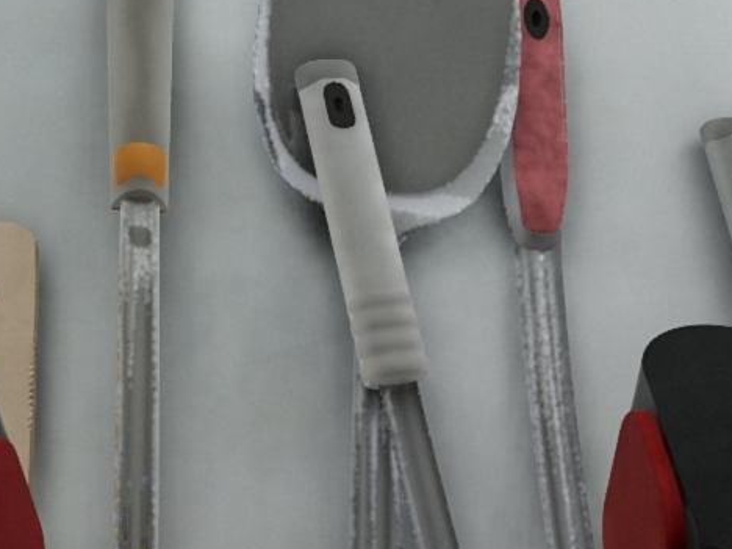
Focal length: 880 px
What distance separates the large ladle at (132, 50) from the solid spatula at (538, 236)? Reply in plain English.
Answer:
approx 145 millimetres
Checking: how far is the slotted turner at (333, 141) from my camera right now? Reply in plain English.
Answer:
274 millimetres.
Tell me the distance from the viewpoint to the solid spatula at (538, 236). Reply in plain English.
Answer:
The depth is 301 millimetres.
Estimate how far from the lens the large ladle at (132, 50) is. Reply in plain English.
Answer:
The camera is 271 millimetres from the large ladle at (132, 50).
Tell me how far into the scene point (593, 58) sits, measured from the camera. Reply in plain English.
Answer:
Somewhere near 350 millimetres.
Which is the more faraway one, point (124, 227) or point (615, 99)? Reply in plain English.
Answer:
Point (615, 99) lies farther out.
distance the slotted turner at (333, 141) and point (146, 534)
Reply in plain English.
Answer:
Somewhere around 129 millimetres.
